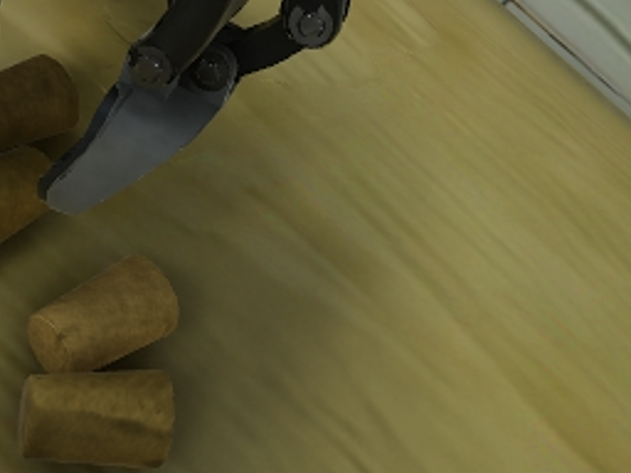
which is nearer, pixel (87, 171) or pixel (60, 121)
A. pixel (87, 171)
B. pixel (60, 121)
A.

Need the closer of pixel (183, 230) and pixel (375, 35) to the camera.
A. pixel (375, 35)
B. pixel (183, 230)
B.

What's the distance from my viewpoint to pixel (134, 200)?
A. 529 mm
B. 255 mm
B.

